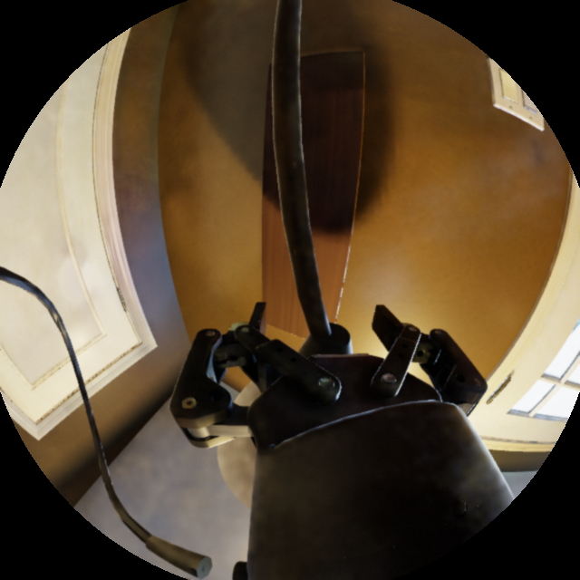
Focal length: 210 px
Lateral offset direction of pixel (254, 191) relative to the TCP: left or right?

left

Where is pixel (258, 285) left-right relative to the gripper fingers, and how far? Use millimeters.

left 103

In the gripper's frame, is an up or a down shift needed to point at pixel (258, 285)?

down

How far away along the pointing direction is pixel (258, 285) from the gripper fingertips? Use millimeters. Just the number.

371

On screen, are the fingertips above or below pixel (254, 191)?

below

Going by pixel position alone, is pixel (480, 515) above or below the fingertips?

below

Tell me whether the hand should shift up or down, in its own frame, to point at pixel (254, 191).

up

